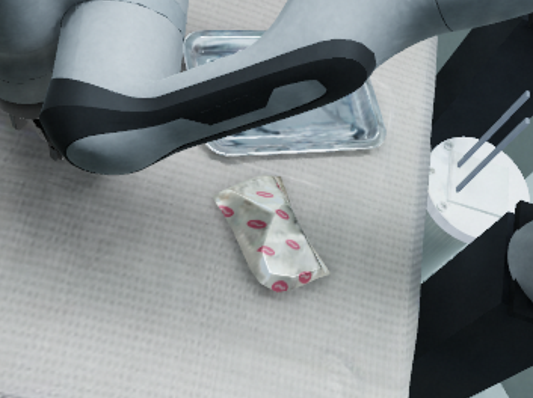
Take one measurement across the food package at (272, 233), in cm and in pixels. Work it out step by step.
Real size ≈ 7.4 cm
Edge pixels: (241, 250), (297, 221)
Apparent size = √((297 − 241)² + (250 − 221)²) = 63 px
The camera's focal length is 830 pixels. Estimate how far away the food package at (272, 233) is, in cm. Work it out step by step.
Distance = focal length × real size / apparent size = 830 × 7.4 / 63 = 97.5 cm
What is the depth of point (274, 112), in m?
0.586
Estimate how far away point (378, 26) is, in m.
0.538
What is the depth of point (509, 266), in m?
1.077
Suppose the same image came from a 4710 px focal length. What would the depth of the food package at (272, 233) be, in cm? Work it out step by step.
Distance = focal length × real size / apparent size = 4710 × 7.4 / 63 = 553.2 cm
